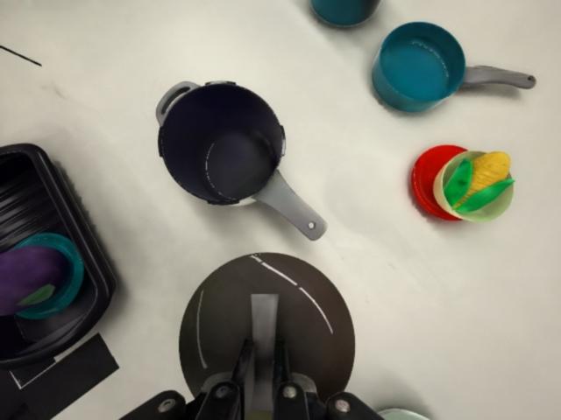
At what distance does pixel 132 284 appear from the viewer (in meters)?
0.251

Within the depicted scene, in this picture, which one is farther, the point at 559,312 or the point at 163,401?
the point at 559,312

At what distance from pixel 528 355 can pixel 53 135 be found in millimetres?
675

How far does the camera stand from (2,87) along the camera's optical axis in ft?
0.930

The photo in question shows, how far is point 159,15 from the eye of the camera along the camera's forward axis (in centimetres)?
29.8

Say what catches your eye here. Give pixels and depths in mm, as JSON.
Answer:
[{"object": "black pot", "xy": [211, 150], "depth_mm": 270}, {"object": "teal frying pan", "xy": [425, 51], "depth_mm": 288}, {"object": "purple toy", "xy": [39, 281], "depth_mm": 205}]

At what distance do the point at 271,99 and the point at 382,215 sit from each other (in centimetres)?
22.1

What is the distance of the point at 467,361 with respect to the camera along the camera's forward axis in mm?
241

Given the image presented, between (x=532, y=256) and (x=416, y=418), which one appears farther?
(x=532, y=256)

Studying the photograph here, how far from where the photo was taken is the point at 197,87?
0.187 metres

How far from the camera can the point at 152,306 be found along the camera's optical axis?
248mm

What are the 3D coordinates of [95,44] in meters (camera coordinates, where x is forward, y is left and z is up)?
(0.292, 0.271, 0.243)

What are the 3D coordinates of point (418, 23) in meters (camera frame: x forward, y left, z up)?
(0.264, -0.183, 0.247)

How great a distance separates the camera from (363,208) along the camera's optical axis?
0.862ft

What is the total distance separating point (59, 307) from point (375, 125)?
456mm

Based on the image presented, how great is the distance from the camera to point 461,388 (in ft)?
0.778

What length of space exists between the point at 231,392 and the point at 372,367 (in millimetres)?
242

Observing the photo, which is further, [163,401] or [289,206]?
[289,206]
